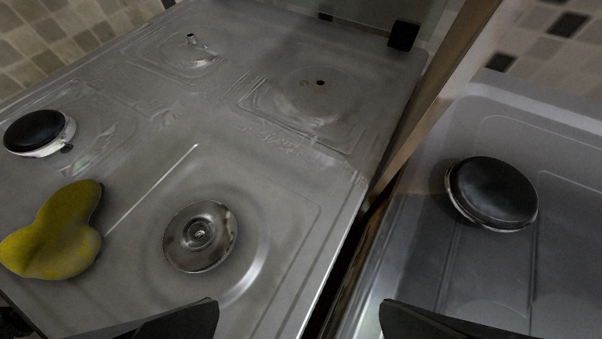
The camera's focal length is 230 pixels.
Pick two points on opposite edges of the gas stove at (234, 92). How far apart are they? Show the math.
Real span ≈ 56.7 cm
Edges: (32, 85), (409, 99)
Span in pixels = √((409 - 32)² + (99 - 85)²) = 377 px
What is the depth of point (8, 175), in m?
0.271
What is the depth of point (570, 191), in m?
0.266
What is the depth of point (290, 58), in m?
0.387
